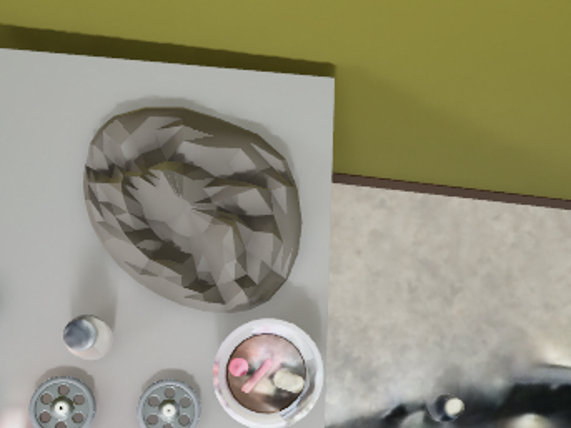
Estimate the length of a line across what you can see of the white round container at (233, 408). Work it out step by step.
Physical size ≈ 9.4 cm
Edges: (213, 373), (322, 373)
Size in the image = 322 − 213 = 109 px
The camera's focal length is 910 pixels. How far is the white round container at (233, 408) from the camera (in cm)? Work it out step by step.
Depth = focal length × physical size ÷ size in the image = 910 × 9.4 ÷ 109 = 78.5 cm
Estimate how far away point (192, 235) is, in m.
0.82
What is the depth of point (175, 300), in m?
0.81
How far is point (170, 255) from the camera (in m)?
0.81
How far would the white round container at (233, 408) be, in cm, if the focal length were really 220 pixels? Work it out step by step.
Depth = focal length × physical size ÷ size in the image = 220 × 9.4 ÷ 109 = 19.0 cm
